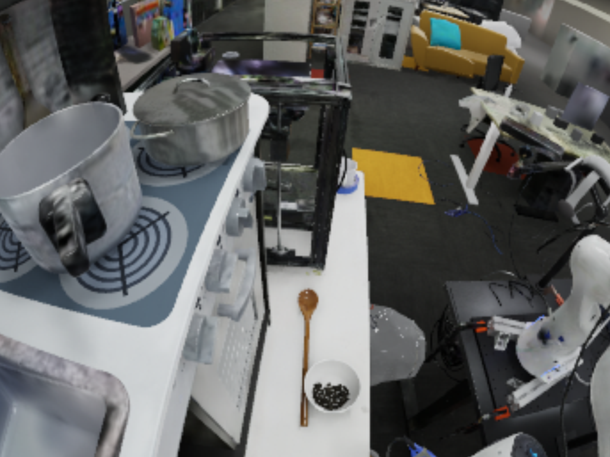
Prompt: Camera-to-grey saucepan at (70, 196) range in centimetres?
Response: 17 centimeters

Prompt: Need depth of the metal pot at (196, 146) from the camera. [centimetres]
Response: 30 centimeters

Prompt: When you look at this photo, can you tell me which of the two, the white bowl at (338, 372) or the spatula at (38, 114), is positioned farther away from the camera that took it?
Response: the white bowl

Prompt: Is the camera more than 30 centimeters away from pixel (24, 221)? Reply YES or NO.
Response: NO

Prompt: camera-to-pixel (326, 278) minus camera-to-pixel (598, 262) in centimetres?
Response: 38 centimeters

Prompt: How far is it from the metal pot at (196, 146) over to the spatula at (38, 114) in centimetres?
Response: 23 centimeters

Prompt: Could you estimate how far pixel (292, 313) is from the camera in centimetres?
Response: 80 centimeters

